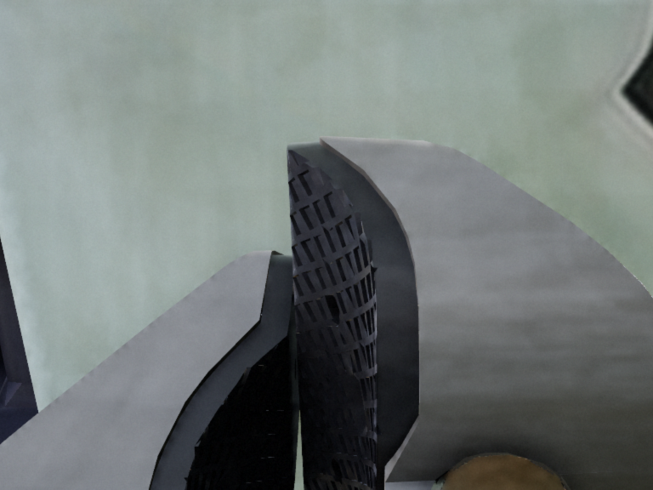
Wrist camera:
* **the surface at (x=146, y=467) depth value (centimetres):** 7
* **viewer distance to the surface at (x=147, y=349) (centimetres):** 8
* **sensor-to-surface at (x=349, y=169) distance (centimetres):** 6
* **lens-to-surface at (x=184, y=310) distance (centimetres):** 8
